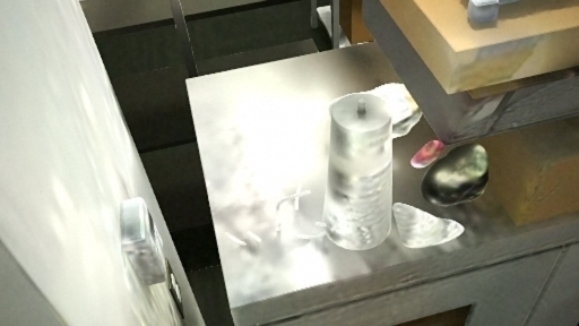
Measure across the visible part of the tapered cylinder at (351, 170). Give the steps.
True size ≈ 7.2 cm
Endpoints: (327, 169), (392, 173)
Apparent size = sqrt((392 - 327)^2 + (173 - 169)^2) = 65 px
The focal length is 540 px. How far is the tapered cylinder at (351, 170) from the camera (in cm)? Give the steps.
Depth = focal length * true size / apparent size = 540 * 7.2 / 65 = 59.8 cm
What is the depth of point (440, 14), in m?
0.524
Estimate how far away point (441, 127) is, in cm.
61.0
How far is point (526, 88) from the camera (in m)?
0.538
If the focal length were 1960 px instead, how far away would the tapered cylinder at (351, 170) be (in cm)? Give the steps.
Depth = focal length * true size / apparent size = 1960 * 7.2 / 65 = 217.1 cm
